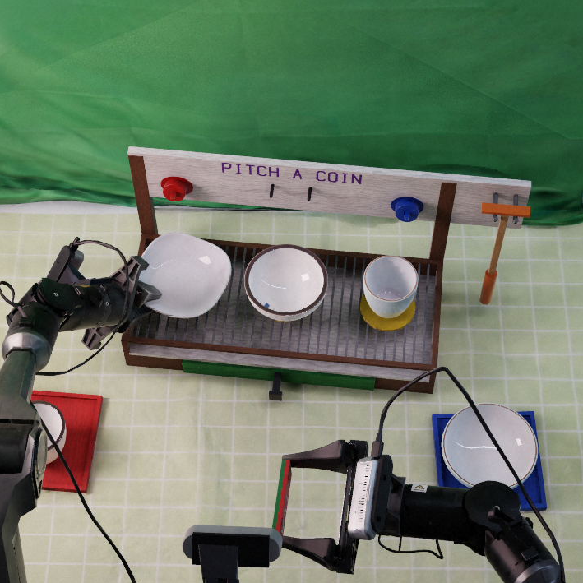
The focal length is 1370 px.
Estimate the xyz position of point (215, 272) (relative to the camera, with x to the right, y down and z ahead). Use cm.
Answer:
(-10.5, -2.6, 190.8)

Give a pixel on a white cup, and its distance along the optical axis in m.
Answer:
(380,279), 1.884 m

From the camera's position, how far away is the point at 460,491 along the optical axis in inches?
57.61

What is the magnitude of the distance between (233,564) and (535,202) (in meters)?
0.987

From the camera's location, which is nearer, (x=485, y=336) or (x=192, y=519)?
(x=192, y=519)

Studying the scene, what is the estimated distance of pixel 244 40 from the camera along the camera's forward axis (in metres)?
1.773

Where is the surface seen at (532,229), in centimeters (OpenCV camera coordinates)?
(36.0, -9.3, 204.7)

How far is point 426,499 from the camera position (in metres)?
1.457

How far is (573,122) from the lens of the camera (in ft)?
6.179

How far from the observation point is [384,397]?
6.258 ft

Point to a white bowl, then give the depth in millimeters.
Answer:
[286,273], 1905 millimeters

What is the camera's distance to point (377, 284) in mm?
1889

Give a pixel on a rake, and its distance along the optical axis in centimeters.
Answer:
(506,208), 176.2 centimeters

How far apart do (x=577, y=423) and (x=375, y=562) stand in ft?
1.132

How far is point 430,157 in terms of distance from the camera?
196.2cm

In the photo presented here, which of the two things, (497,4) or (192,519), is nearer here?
(497,4)

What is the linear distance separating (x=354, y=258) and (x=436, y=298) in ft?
0.423

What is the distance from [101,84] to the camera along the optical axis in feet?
6.202

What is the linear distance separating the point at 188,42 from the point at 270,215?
360 mm
